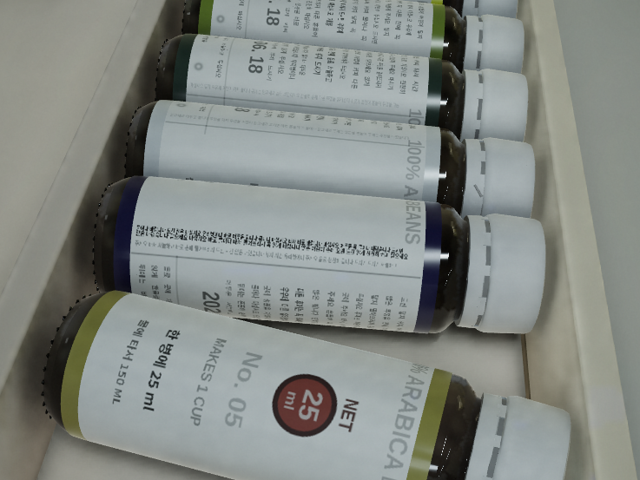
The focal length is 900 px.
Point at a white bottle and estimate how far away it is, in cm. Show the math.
Pixel: (378, 242)
Edges: (93, 238), (467, 271)
Span in the image = √((467 - 93)² + (271 - 238)²) = 375 px
True span ≈ 6.4 cm
Depth = focal length × true span / span in the image = 900 × 6.4 / 375 = 15.4 cm
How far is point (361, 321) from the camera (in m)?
0.161
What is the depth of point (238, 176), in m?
0.169
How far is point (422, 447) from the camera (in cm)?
12.8
